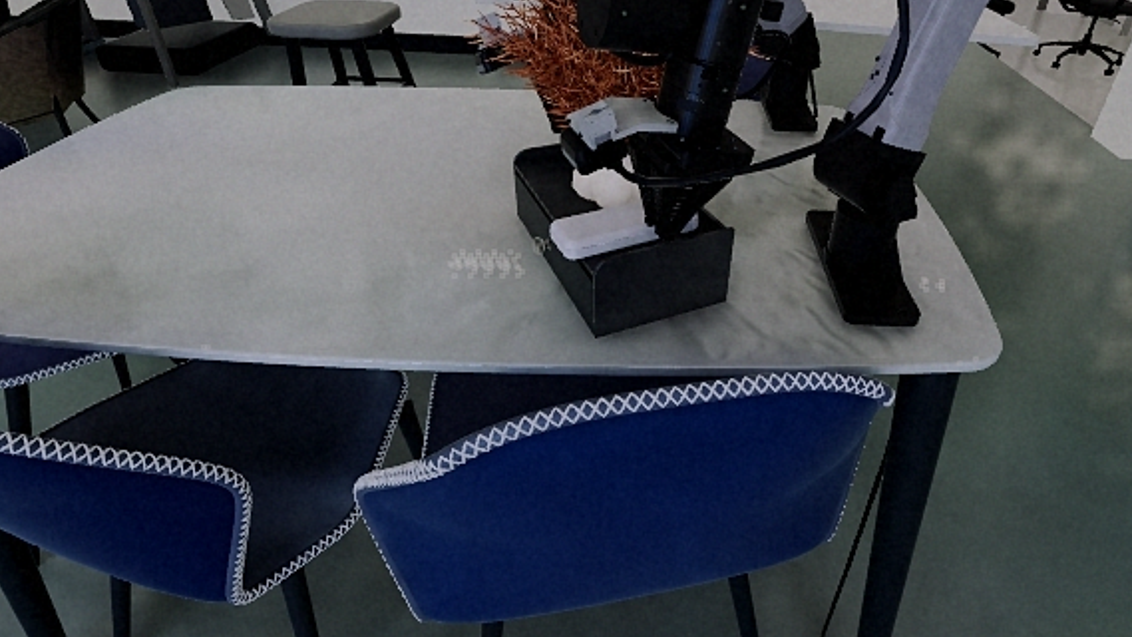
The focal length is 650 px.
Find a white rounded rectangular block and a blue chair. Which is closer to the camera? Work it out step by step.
White rounded rectangular block: pixel (587, 243), depth ≈ 56.4 cm
Blue chair: pixel (649, 464), depth ≈ 42.4 cm
Comparison: 42.4 < 56.4
Answer: blue chair
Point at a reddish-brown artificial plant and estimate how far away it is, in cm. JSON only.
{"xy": [573, 72], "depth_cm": 58.5}
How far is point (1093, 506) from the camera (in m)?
1.286
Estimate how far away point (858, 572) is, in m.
1.160
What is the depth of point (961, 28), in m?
0.546
